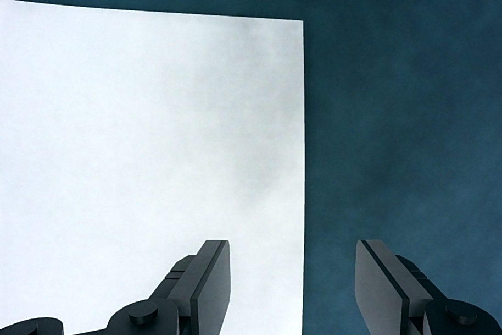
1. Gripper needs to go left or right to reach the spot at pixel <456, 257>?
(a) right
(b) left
(a) right
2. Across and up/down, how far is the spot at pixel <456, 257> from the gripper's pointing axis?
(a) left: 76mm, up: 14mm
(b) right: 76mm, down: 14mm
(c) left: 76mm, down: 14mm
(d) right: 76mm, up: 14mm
(b) right: 76mm, down: 14mm
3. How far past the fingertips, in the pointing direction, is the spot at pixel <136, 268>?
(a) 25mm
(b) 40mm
(b) 40mm
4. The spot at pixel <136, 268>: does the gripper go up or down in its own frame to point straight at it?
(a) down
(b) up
(a) down
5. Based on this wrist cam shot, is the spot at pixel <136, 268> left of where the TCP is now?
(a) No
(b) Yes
(b) Yes
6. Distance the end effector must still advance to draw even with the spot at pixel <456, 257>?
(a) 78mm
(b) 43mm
(b) 43mm
